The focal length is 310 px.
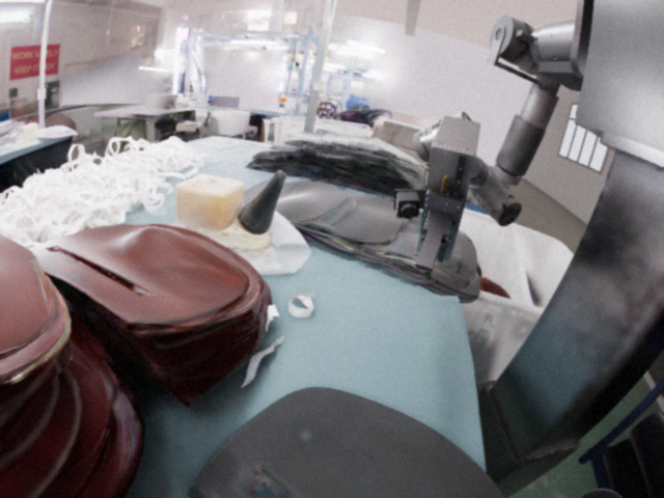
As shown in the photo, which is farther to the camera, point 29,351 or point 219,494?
point 219,494

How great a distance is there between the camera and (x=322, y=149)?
3.493ft

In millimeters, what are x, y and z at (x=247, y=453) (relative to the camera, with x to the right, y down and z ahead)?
(-83, 202, 250)

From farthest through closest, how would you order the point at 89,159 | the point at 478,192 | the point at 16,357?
1. the point at 89,159
2. the point at 478,192
3. the point at 16,357

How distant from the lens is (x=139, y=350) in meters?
0.24

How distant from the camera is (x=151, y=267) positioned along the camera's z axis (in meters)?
0.33

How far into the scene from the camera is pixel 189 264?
33.8cm

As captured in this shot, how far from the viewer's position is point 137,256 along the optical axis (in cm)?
33.4

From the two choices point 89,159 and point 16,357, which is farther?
point 89,159

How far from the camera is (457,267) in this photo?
626 mm

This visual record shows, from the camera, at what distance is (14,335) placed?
9.3 cm

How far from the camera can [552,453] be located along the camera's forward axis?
0.30 m

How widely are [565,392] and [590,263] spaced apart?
153 mm

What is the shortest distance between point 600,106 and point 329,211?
61.0 cm

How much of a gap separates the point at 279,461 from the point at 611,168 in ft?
1.55

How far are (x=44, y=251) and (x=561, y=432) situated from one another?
0.69m

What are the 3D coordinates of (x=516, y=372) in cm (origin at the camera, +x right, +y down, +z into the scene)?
(26.3, 17.7, 36.2)
